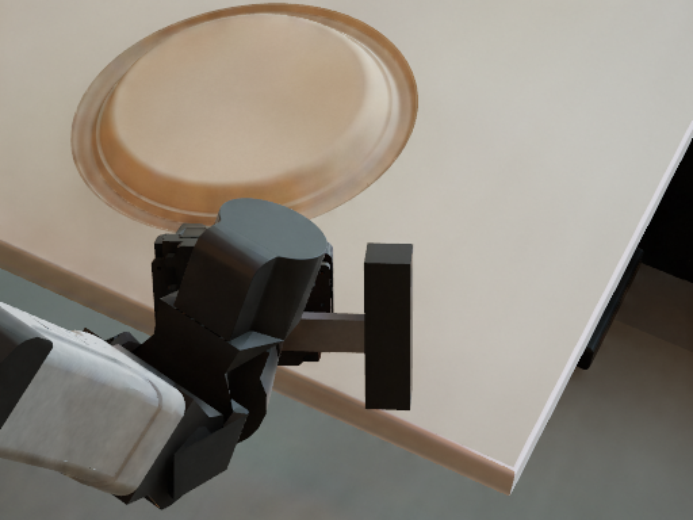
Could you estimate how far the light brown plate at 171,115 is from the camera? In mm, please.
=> 1110
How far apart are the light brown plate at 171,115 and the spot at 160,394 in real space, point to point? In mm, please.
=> 374
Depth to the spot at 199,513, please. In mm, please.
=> 1891
